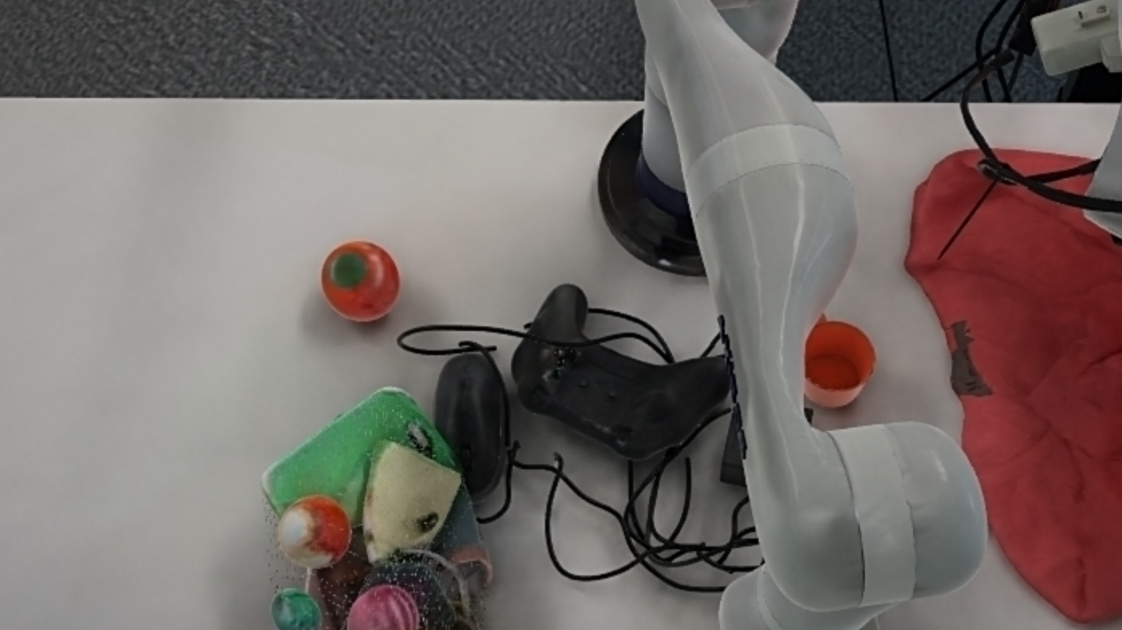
What's the grasp width for the red toy tomato?
[1] 0.08 metres
[2] 0.06 metres
2
How far off is the red toy tomato from whoever took this picture?
[1] 1.31 metres
[2] 0.65 metres
[3] 1.87 metres
[4] 0.92 metres
1
Using depth, how far is the black game controller at (556, 378) from the red toy tomato at (367, 294)?
[1] 0.25 metres
[2] 0.16 metres
[3] 0.10 metres
2
From the camera, how far is the black game controller at (556, 378)?
[1] 0.70 metres
[2] 1.27 metres
2
